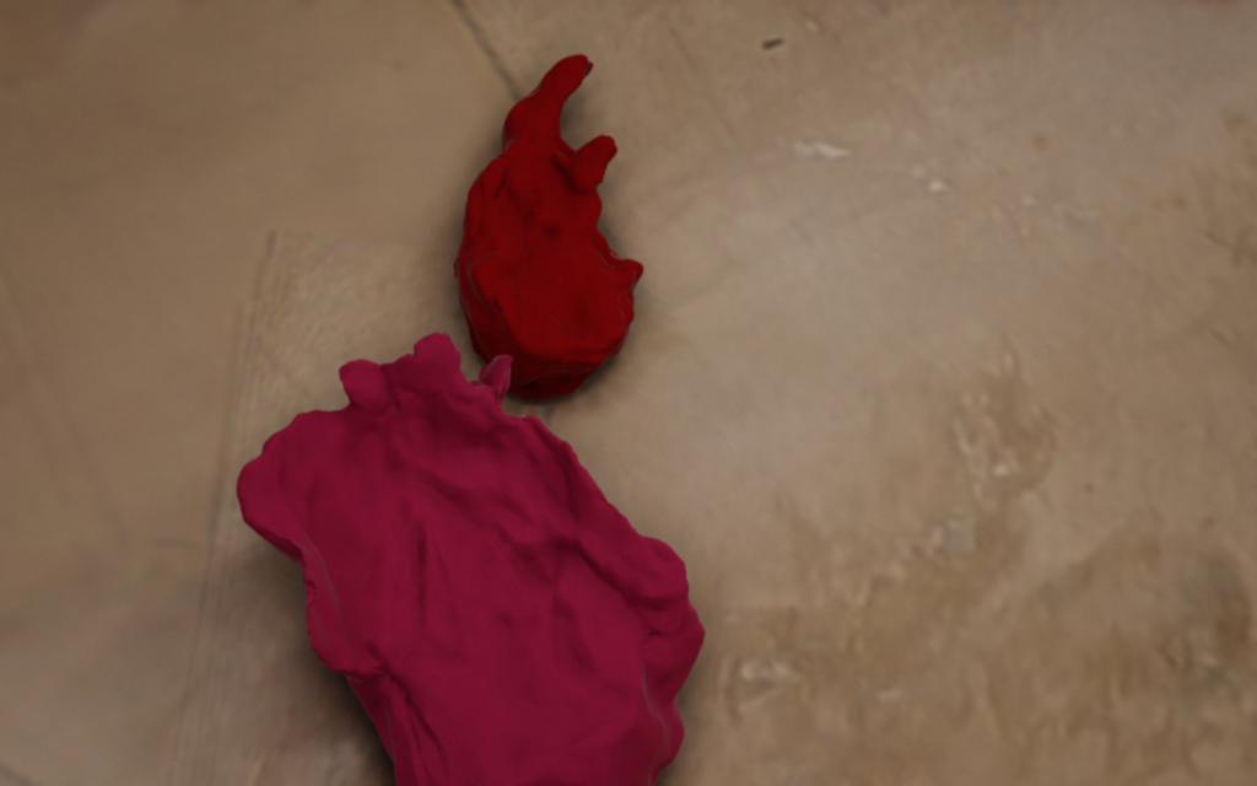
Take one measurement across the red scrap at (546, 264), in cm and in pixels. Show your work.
Real size ≈ 4.7 cm
Opposite edges: (512, 107), (574, 390)
Apparent size = sqrt((574 - 512)^2 + (390 - 107)^2) = 290 px
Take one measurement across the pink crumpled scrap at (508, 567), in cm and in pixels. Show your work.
Real size ≈ 4.5 cm
Opposite edges: (340, 672), (612, 504)
Apparent size = sqrt((612 - 340)^2 + (672 - 504)^2) = 320 px
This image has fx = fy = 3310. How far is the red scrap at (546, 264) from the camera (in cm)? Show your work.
Depth = focal length * real size / apparent size = 3310 * 4.7 / 290 = 53.6 cm
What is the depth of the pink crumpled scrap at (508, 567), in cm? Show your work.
Depth = focal length * real size / apparent size = 3310 * 4.5 / 320 = 46.5 cm
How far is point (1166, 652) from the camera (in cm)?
48.9
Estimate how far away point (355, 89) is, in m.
0.527
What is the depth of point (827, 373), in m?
0.508
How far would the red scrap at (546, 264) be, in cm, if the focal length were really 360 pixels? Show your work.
Depth = focal length * real size / apparent size = 360 * 4.7 / 290 = 5.8 cm
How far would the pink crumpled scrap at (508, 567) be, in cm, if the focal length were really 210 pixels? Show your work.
Depth = focal length * real size / apparent size = 210 * 4.5 / 320 = 3.0 cm
